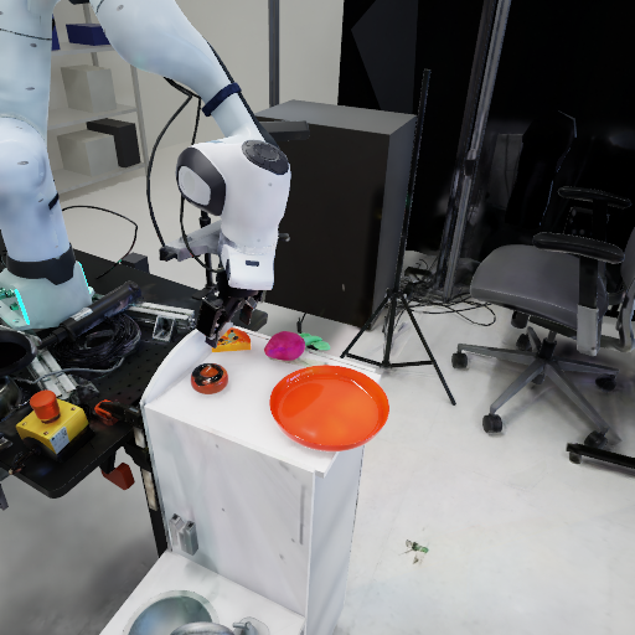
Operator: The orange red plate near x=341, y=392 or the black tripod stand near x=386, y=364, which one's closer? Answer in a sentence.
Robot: The black tripod stand near x=386, y=364 and the orange red plate near x=341, y=392 differ in depth, and the closer of them is the orange red plate.
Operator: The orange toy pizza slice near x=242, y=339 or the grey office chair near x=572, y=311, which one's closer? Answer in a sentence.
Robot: The grey office chair near x=572, y=311 and the orange toy pizza slice near x=242, y=339 differ in depth, and the closer of them is the orange toy pizza slice.
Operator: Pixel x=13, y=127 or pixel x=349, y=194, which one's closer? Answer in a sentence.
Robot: Pixel x=349, y=194 and pixel x=13, y=127 differ in depth, and the closer of them is pixel x=13, y=127.
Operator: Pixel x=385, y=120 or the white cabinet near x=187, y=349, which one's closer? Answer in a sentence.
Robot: The white cabinet near x=187, y=349 and pixel x=385, y=120 differ in depth, and the closer of them is the white cabinet near x=187, y=349.
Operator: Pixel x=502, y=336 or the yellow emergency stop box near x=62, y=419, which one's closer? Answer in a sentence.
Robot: The yellow emergency stop box near x=62, y=419 and pixel x=502, y=336 differ in depth, and the closer of them is the yellow emergency stop box near x=62, y=419.
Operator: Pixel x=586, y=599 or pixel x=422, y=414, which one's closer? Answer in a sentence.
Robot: Pixel x=422, y=414 and pixel x=586, y=599 differ in depth, and the closer of them is pixel x=586, y=599.
